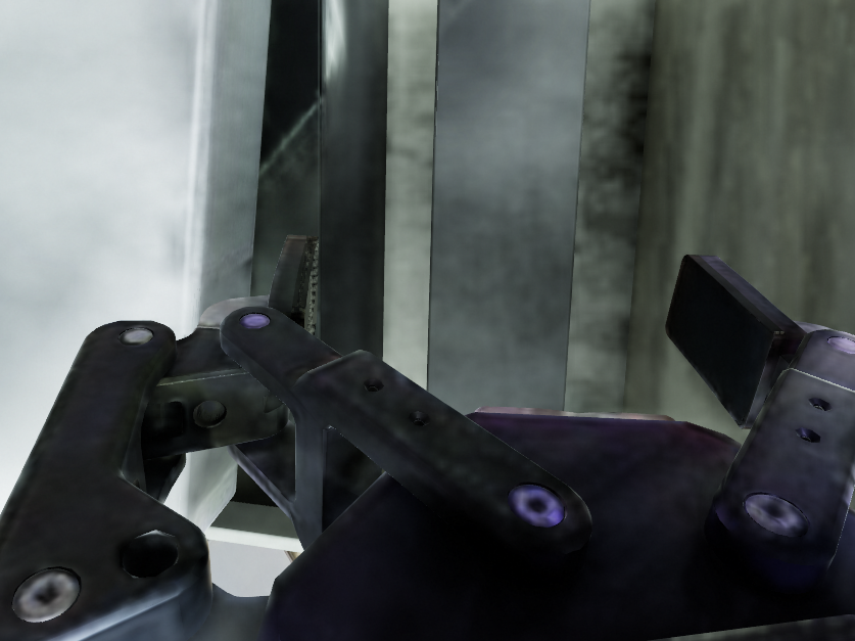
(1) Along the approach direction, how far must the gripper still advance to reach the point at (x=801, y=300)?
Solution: 1.2 cm
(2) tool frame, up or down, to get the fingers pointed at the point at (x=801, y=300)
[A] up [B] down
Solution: B
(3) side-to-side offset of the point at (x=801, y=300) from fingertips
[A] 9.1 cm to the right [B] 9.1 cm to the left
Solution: A
